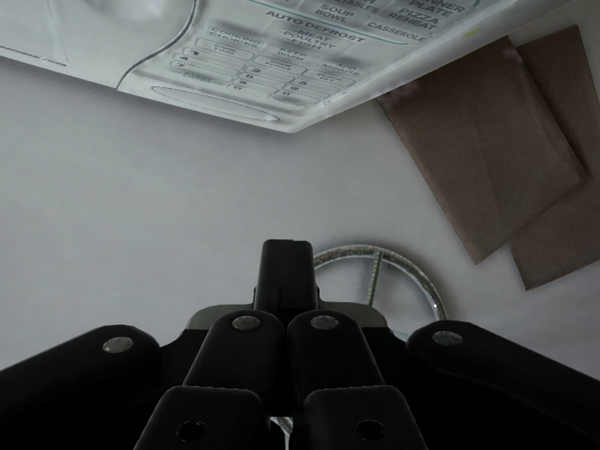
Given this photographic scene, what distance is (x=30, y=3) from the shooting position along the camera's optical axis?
0.692ft

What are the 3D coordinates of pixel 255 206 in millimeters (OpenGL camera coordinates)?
(-27, 11, -349)

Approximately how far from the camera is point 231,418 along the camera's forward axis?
6.5 cm

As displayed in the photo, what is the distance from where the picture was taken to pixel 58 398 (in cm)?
7.7

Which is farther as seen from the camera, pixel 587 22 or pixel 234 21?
pixel 587 22

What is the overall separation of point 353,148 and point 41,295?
0.655 feet

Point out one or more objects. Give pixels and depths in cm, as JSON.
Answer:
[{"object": "metal wire utensil", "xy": [417, 273], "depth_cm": 37.2}, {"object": "brown napkin", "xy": [474, 126], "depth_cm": 38.8}]

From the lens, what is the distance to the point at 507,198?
0.396 meters

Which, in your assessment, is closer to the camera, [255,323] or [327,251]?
[255,323]

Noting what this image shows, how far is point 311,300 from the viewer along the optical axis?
0.344 ft

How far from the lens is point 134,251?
32.8 centimetres

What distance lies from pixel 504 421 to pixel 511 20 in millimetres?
102

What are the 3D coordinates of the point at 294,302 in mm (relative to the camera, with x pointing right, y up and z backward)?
(-1, -14, -104)

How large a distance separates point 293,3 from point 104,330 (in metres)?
0.108

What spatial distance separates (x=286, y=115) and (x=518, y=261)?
20.7 centimetres

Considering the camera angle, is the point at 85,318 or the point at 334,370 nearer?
the point at 334,370

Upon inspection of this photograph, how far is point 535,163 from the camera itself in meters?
0.403

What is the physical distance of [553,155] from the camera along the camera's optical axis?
40.6 centimetres
